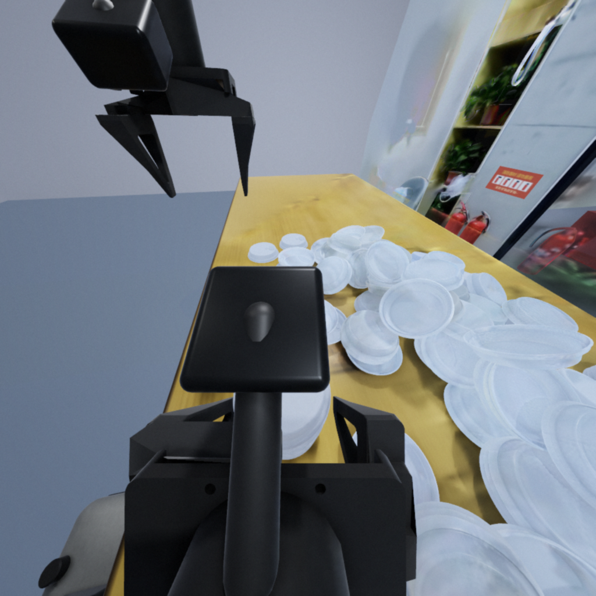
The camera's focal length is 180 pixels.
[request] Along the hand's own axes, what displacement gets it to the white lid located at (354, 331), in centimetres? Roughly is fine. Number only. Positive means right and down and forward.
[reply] +9, -5, +9
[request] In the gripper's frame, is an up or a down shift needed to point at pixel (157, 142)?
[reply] up
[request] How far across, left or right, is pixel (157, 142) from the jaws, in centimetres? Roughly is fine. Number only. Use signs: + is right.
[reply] -15
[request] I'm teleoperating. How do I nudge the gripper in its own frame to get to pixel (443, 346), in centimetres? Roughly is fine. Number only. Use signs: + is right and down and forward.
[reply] +21, -3, +8
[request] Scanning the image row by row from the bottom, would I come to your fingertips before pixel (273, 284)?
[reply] yep
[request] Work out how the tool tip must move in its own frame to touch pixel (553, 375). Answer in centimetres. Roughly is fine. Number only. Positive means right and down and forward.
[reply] +28, -2, +2
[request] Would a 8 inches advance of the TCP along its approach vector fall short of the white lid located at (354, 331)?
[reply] nope
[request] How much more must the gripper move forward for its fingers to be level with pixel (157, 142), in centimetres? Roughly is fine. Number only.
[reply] 4
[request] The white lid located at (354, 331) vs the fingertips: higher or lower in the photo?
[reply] higher
